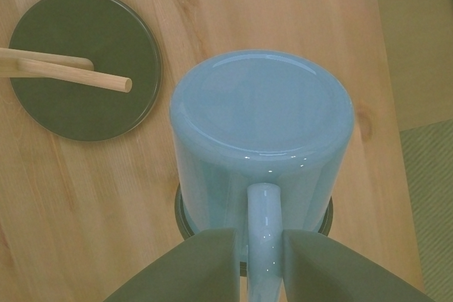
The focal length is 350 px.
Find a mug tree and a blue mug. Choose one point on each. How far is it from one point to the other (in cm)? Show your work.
Mug tree: at (62, 41), depth ≈ 35.3 cm
Blue mug: at (264, 131), depth ≈ 13.4 cm
Difference in the image plane ≈ 21.5 cm
Depth difference = 35.3 − 13.4 = 21.9 cm
Distance = √(difference in the image plane² + depth difference²) = √(21.5² + 21.9²) = 30.7 cm
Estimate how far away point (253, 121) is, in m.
0.138
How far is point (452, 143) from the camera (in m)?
1.166
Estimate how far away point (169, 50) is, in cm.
37.4
